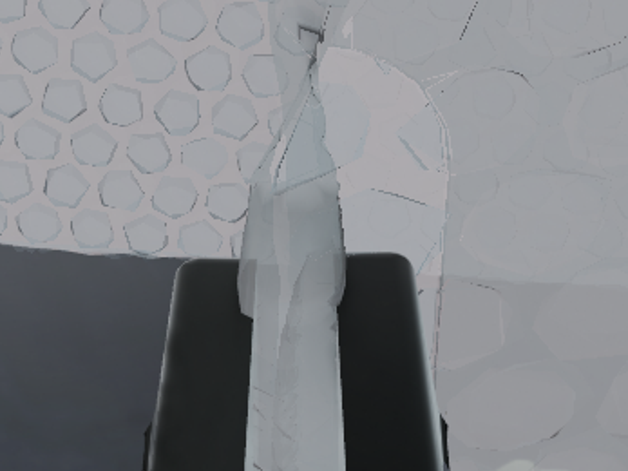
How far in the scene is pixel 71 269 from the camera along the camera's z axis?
0.281 metres

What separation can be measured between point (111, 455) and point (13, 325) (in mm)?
45

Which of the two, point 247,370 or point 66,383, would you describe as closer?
point 247,370

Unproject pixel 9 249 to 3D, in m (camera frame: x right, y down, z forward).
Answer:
(-0.068, 0.003, 0.278)

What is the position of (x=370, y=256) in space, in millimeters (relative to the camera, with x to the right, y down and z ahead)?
(5, 2, 106)

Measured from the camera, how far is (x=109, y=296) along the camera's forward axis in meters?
0.285

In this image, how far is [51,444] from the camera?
0.309 m

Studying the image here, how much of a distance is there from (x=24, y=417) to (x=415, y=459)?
235 mm

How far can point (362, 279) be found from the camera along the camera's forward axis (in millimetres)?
103

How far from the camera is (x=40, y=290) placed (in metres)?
0.284

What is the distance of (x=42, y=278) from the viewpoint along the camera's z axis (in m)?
0.282

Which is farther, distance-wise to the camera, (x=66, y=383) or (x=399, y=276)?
(x=66, y=383)

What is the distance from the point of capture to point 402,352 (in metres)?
0.095

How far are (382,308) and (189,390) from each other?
1.8cm

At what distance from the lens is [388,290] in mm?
102

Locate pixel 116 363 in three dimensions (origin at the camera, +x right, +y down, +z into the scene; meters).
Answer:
(-0.047, 0.030, 0.295)

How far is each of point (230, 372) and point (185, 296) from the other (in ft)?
0.036

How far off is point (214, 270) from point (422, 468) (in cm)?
2.9

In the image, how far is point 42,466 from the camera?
1.025ft

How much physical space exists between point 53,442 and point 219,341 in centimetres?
22.4
